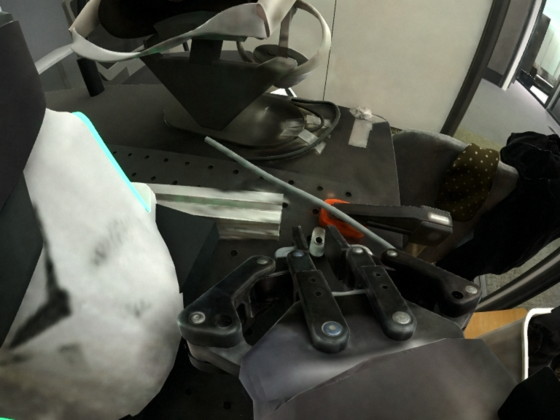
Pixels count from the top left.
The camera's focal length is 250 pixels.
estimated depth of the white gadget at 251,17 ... 9.7 cm
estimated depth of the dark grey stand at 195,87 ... 22.6 cm
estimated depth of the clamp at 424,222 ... 15.9 cm
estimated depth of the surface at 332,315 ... 7.8 cm
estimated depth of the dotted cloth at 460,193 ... 34.5 cm
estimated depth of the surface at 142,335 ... 8.5 cm
